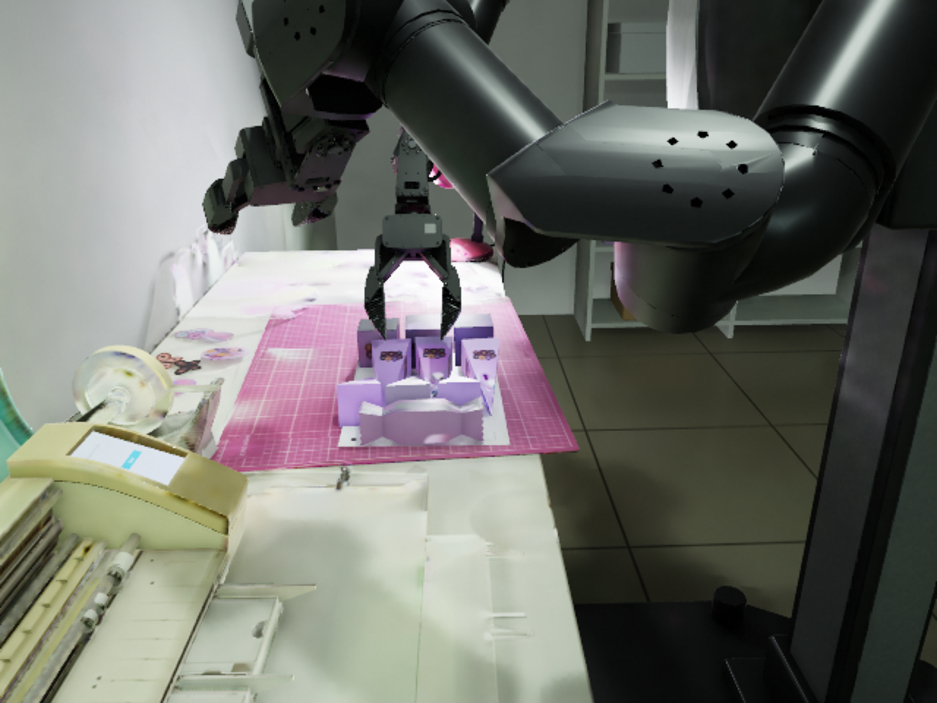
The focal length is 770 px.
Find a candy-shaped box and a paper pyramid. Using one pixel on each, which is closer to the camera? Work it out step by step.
Candy-shaped box: pixel (409, 413), depth ~ 93.2 cm
Paper pyramid: pixel (486, 361), depth ~ 109.4 cm
Depths: 93.2 < 109.4
Closer: candy-shaped box
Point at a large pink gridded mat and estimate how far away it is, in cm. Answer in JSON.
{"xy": [295, 339], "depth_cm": 129.3}
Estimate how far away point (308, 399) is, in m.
1.079
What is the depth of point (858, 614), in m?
0.913
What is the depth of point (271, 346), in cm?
126.3
